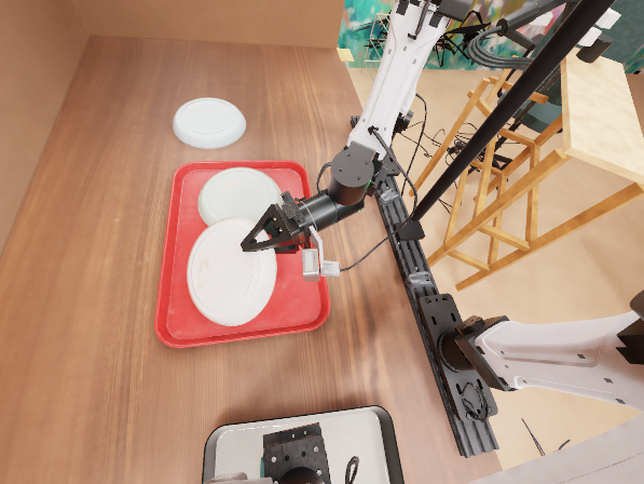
Query: Looking at this photo, is the white plate at (219, 274) farther from the camera than the point at (610, 413)? Yes or no?
Result: No
Query: Can you tell me which is farther away, the point at (426, 333) or the point at (518, 428)? Reply in plain English.
Result: Of the point at (426, 333) and the point at (518, 428), the one sitting further away is the point at (518, 428).
Query: Distance of the point at (31, 456) from the lens? No need to be exact. Reply in plain English.
Result: The point at (31, 456) appears at a camera distance of 35cm.
Query: Can you tell if the point at (480, 48) is closer to the camera than the point at (140, 328)? Yes or no?
Result: No
Query: What depth does the camera see the point at (521, 219) at? No need to be exact. Reply in plain English.
Result: From the viewpoint of this photo, the point at (521, 219) is 176cm away.
